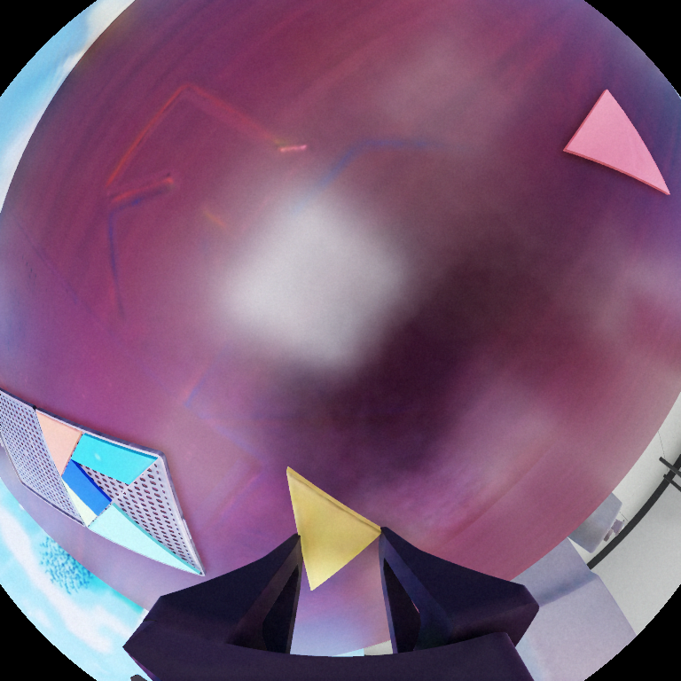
Please report how much more distance separates the camera from the orange triangle @ (62, 434) than from the large pink triangle @ (598, 145). [inches] No need to be exact. Just the number.
2
Please report how much more distance separates the camera from the large light blue triangle @ (142, 541) than from the yellow triangle @ (317, 521). [inches] No need to be exact. Just the number.
3
Please report how much more distance separates the camera from the blue parallelogram @ (118, 469) than from point (271, 237). [inches] No need to be exact. Just the number.
1
Please report how much more distance separates the camera from the perforated tray @ (27, 405) than from point (107, 216). [inches] No need to be exact. Just the number.
1
Please report how much more distance separates the camera from point (37, 390) than from point (215, 191). [inches] No need to be exact. Just the number.
1
